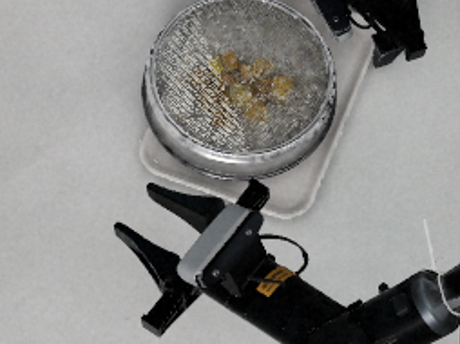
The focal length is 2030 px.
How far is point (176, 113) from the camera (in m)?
2.16
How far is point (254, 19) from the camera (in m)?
2.21
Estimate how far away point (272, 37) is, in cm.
220.2
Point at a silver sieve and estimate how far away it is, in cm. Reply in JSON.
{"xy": [232, 167], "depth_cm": 209.6}
